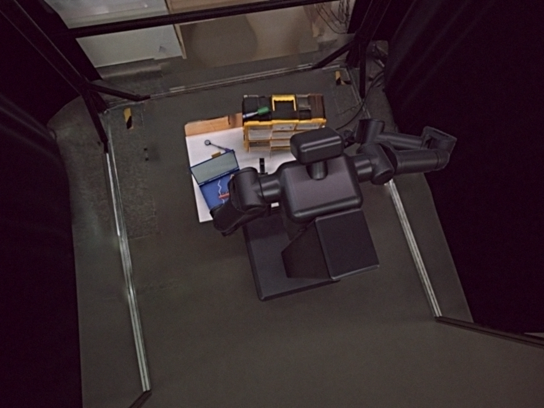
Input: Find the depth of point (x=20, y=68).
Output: About 1.96 meters.
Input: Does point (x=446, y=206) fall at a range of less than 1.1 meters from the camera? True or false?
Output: False.
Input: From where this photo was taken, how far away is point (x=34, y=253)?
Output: It's about 1.74 meters away.
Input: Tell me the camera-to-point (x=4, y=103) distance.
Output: Roughly 1.87 meters.
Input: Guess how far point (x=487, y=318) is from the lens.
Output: It's 2.04 meters away.
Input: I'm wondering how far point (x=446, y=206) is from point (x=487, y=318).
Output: About 0.79 meters.
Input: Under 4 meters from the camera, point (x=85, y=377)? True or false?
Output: True.
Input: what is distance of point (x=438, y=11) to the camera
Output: I'd say 1.86 meters.
